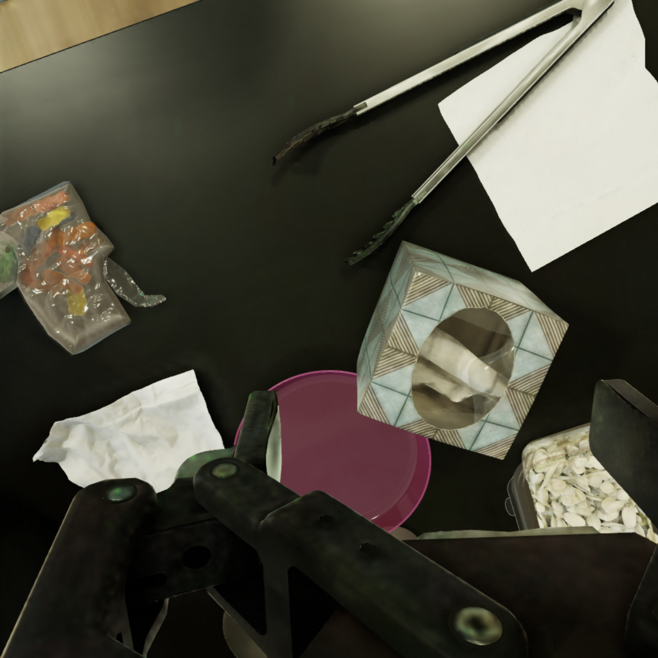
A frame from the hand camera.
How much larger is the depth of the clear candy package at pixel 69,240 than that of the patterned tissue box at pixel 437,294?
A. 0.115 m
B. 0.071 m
A. 0.115 m
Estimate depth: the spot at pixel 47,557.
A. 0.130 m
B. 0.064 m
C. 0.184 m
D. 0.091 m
D. 0.091 m
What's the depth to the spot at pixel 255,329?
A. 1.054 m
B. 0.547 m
B. 0.547 m
